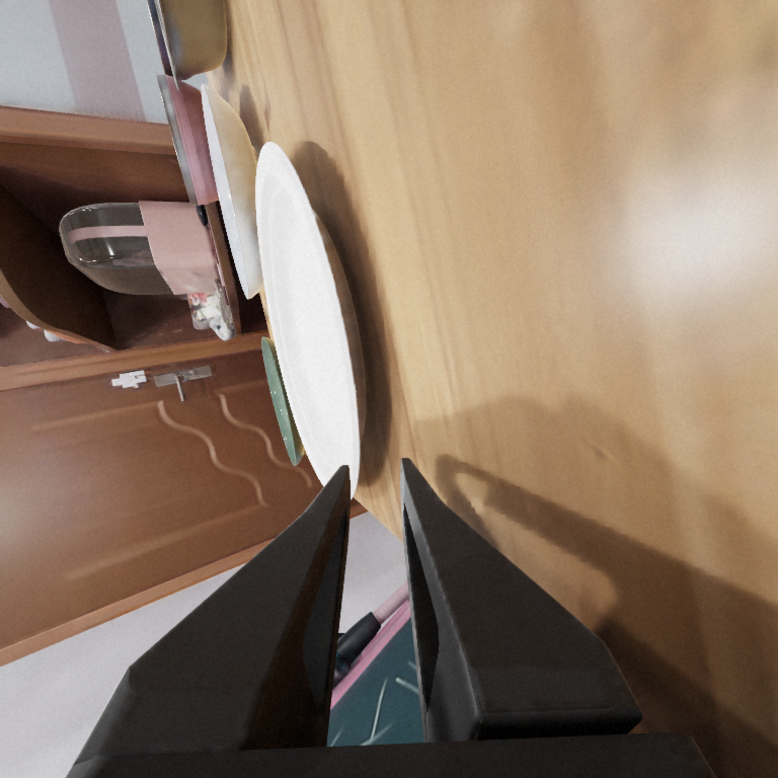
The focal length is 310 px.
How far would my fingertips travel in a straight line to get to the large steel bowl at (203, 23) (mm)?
399 mm.
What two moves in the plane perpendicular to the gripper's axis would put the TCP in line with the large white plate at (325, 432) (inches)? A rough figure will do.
2 in to the left, 3 in down.
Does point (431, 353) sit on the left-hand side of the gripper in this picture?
No.
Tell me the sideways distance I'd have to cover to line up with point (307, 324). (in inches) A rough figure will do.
2 in to the left.
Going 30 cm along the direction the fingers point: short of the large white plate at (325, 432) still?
No.
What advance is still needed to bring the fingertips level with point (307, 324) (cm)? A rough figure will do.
17 cm.
